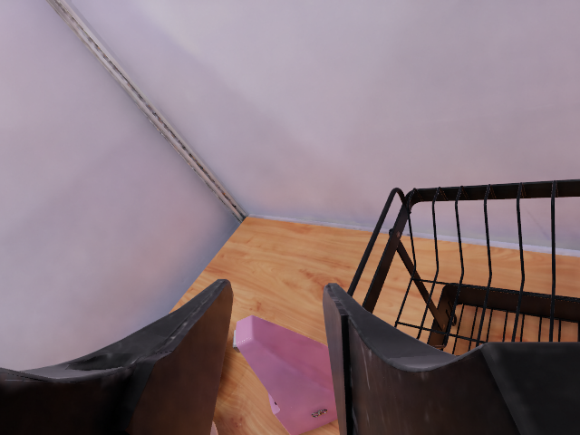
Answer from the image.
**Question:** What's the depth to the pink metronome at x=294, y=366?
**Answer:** From the viewpoint of this photo, the pink metronome at x=294, y=366 is 41.0 cm away.

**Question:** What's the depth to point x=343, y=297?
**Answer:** In camera coordinates, point x=343, y=297 has a depth of 11.8 cm.

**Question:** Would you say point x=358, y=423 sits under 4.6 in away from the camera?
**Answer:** Yes

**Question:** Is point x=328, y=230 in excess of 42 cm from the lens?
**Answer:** Yes

